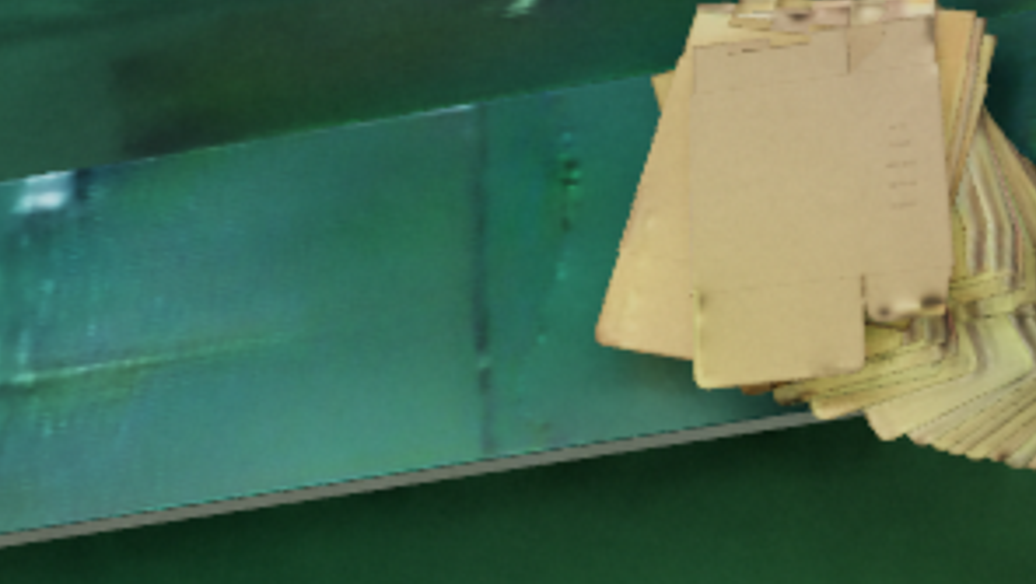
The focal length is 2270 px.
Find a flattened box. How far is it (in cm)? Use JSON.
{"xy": [806, 152], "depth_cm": 219.4}
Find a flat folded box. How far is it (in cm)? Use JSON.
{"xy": [663, 253], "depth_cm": 218.0}
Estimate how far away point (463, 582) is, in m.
2.88
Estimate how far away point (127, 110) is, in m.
2.46
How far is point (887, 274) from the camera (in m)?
2.11
